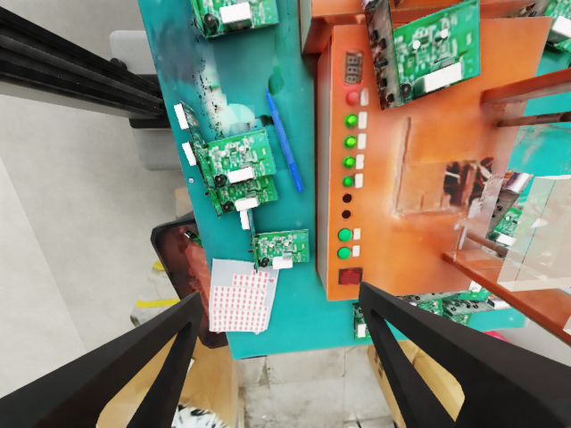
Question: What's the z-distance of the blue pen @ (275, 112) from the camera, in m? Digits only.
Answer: 0.25

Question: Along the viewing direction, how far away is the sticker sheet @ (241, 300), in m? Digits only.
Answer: 0.35

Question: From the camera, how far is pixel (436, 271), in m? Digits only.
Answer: 0.26

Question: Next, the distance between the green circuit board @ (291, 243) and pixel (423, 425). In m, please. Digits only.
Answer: 0.24

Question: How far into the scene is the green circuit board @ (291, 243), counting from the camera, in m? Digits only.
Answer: 0.31

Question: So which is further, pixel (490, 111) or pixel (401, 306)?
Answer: pixel (490, 111)

